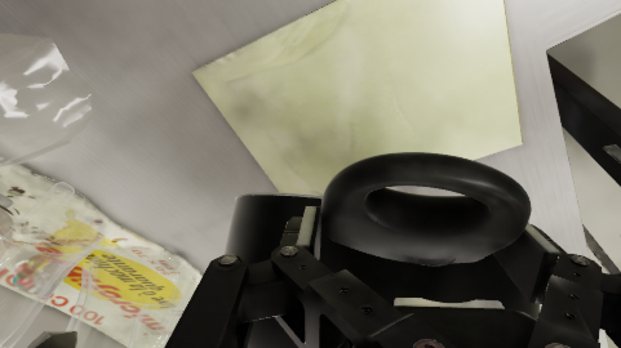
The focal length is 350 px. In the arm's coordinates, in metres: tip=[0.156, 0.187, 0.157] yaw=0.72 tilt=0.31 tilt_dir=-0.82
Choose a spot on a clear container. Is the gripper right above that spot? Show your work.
Clear container: at (7, 213)
Going straight down, the gripper lands at: (375, 60)
Error right in the picture ≈ -0.377 m
Error up in the picture ≈ -0.147 m
Picture right, in the arm's axes = (cos(yaw), sin(yaw)) = (cos(0.72), sin(0.72)) = (0.752, 0.659)
Picture up, in the arm's axes = (-sin(yaw), cos(yaw)) = (-0.659, 0.752)
Move = error right × picture right + error up × picture up = -0.377 × (0.752, 0.659) + (-0.147) × (-0.659, 0.752) = (-0.187, -0.359) m
Target = tip + move = (0.156, 0.187) + (-0.187, -0.359) = (-0.031, -0.172) m
Length of the move = √((-0.187)² + (-0.359)²) = 0.405 m
Lined up (within 0.02 m)? 0.405 ≥ 0.02, so no
